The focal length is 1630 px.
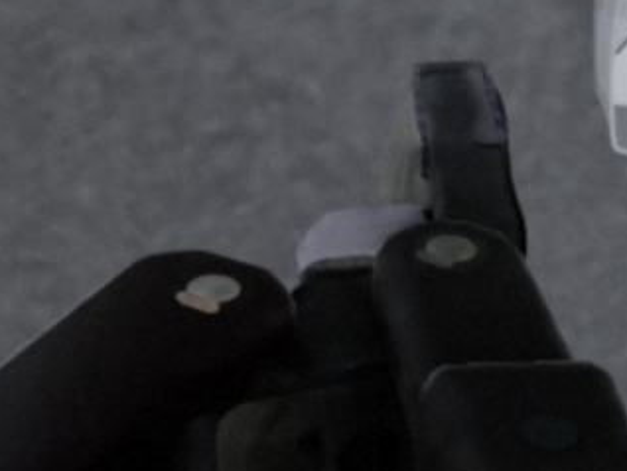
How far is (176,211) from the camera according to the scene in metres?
0.33

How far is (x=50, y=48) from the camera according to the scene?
1.009 feet

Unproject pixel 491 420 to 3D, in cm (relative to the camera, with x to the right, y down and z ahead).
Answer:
(1.1, 1.1, 9.8)

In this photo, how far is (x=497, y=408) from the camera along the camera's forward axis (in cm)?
10.0

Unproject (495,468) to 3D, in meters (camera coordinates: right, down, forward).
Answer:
(0.010, 0.013, 0.094)

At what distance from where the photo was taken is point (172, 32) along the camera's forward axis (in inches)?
12.06

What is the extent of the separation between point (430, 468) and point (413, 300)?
1.8 cm

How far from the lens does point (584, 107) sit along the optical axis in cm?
31.1

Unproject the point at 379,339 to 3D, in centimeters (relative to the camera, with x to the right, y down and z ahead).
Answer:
(0.5, 0.8, 12.5)

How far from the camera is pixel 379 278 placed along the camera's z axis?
0.12 meters

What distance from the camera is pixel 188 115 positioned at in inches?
12.37

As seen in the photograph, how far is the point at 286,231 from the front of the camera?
1.071 ft

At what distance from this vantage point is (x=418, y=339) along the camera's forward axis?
0.374 feet
